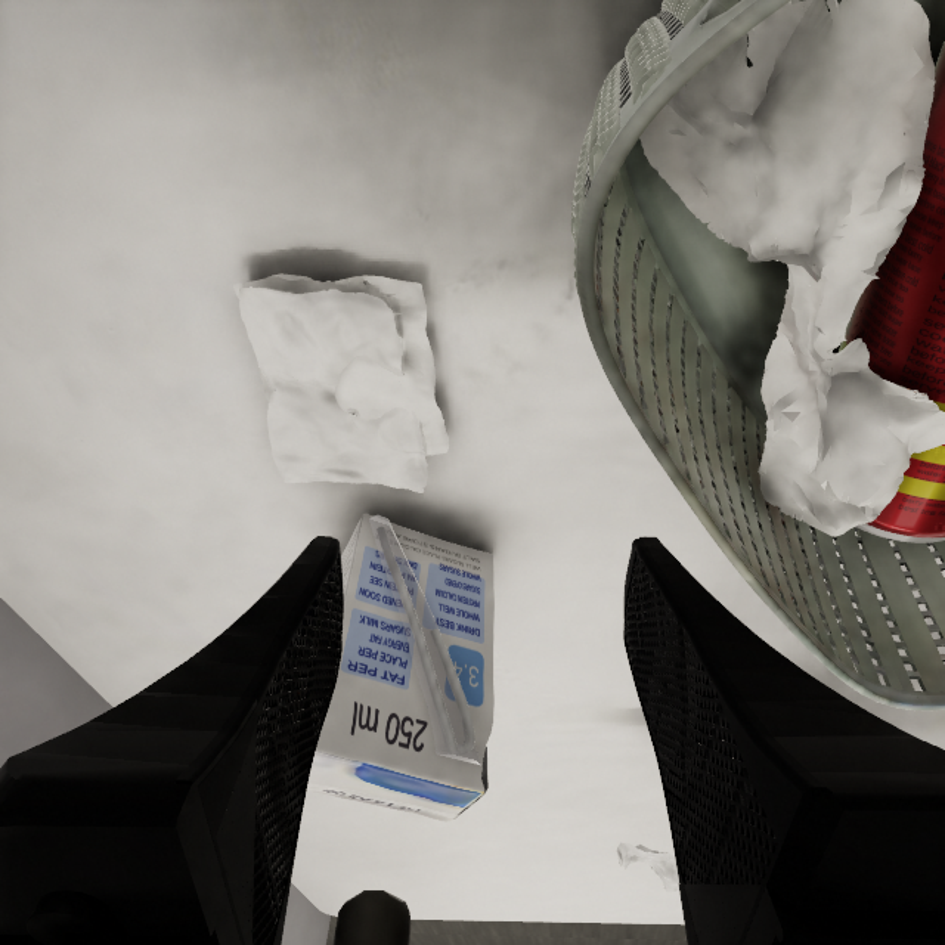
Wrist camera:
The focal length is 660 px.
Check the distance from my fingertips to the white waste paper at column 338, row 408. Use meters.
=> 0.12 m
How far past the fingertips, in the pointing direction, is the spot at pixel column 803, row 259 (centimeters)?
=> 7 cm
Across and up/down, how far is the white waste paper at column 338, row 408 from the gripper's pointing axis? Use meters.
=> left: 0.05 m and down: 0.01 m
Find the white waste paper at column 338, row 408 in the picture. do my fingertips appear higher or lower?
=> lower
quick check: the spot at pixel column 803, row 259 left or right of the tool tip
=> right
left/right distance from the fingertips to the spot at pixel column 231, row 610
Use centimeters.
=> left: 13 cm
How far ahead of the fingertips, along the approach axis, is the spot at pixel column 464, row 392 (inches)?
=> 5 in
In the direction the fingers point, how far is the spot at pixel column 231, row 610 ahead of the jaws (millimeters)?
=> 160 mm
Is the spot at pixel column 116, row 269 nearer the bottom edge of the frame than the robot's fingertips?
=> no
